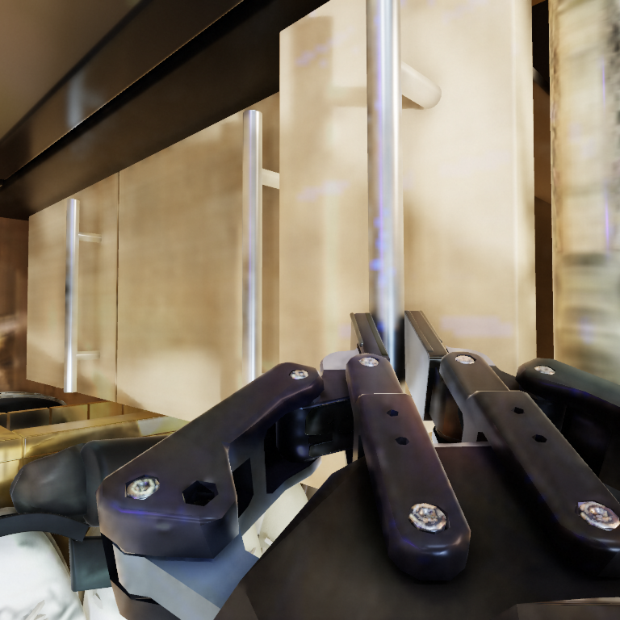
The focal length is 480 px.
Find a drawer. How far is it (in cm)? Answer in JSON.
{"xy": [57, 273], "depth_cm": 60.8}
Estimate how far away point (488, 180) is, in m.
0.175
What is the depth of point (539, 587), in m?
0.066
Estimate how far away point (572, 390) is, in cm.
11.2
